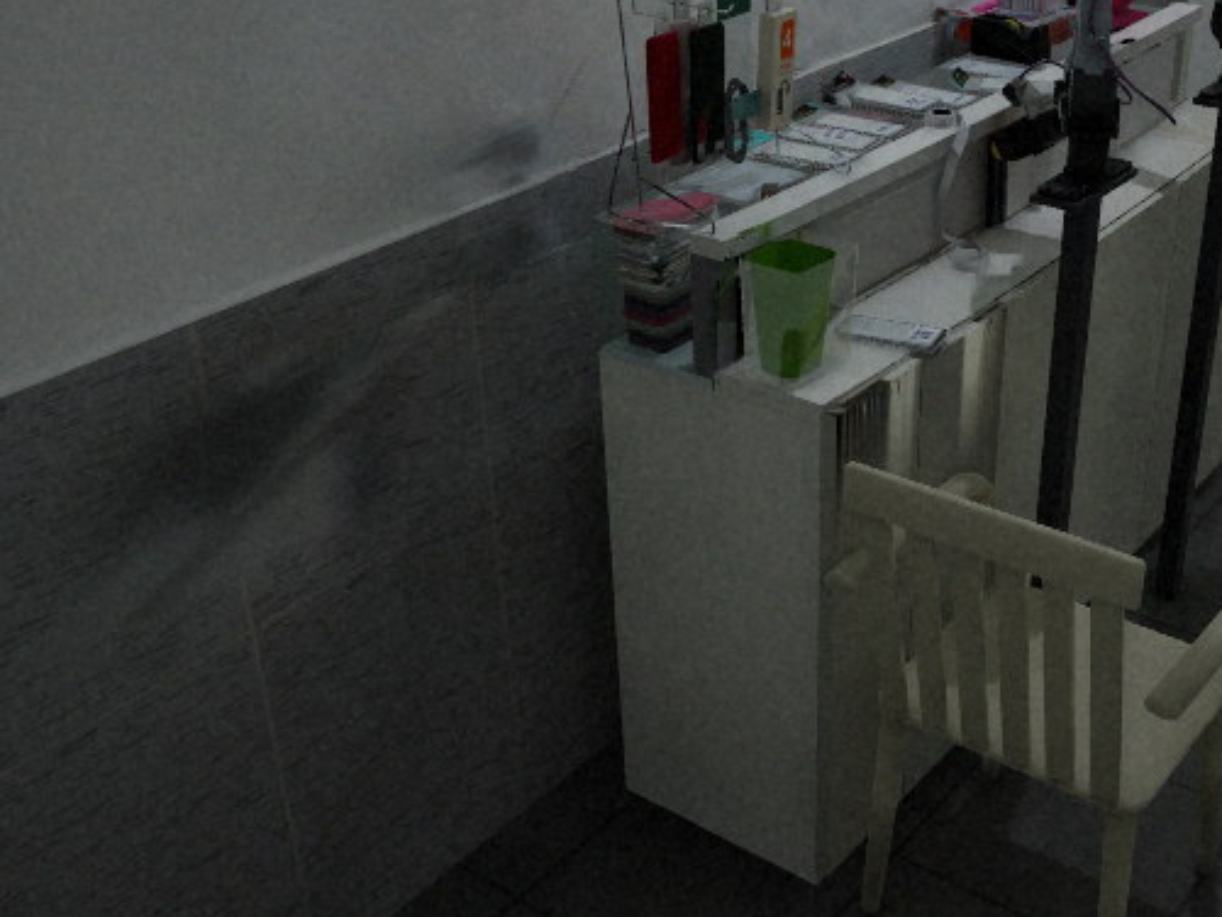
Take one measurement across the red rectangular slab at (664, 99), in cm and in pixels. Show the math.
Real span ≈ 20.9 cm
Edge pixels: (661, 9), (666, 160)
Span in the image = √((666 - 661)² + (160 - 9)²) = 151 px
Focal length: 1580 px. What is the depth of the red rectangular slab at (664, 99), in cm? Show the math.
Distance = focal length × real span / span in the image = 1580 × 20.9 / 151 = 218.7 cm
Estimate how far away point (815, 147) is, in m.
2.58
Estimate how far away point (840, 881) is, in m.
2.64
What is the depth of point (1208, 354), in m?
3.10
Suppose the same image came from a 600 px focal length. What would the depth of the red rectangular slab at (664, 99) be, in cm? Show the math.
Distance = focal length × real span / span in the image = 600 × 20.9 / 151 = 83.0 cm
